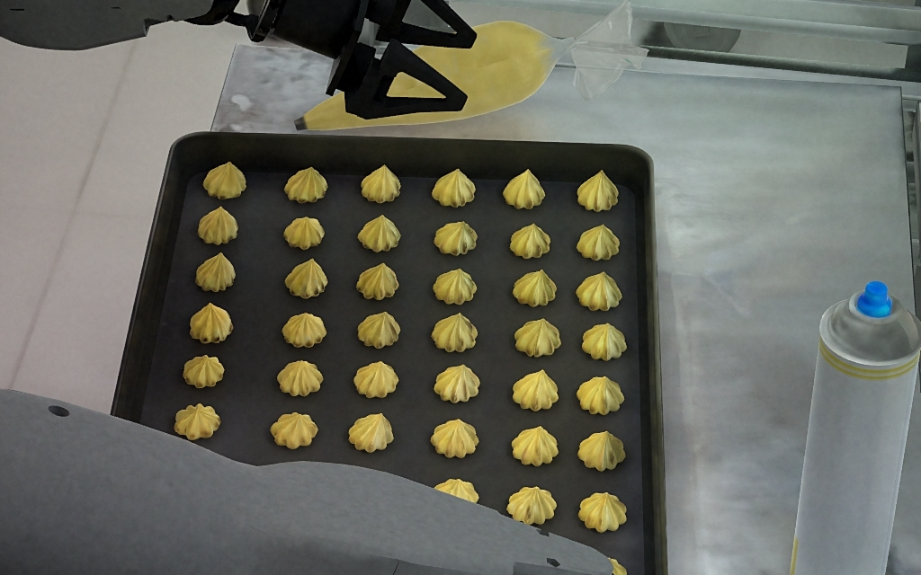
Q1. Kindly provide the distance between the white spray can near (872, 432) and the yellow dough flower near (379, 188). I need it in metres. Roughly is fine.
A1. Close to 0.6m.

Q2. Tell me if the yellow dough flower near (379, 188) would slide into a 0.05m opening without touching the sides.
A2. Yep.

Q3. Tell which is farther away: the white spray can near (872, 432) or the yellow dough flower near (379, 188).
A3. the yellow dough flower

